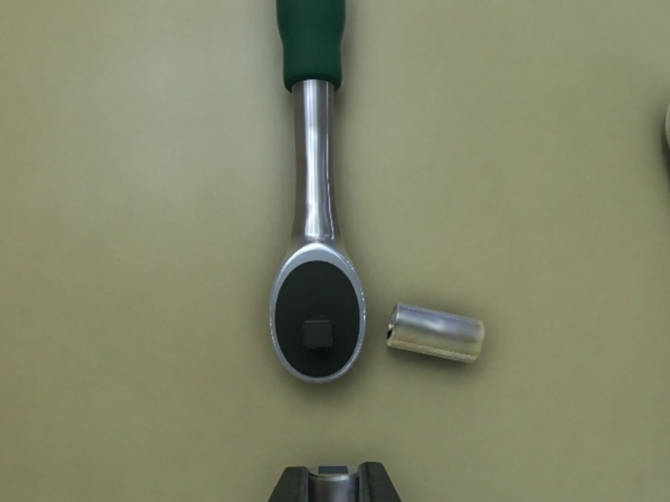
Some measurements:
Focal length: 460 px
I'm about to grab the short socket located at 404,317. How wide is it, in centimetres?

Looks like 1.1 centimetres.

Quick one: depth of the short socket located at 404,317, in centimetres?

Maybe 11.4 centimetres.

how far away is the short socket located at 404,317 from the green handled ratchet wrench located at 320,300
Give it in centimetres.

That's roughly 2.2 centimetres.

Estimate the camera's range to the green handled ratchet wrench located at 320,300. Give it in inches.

Close to 4.4 inches.

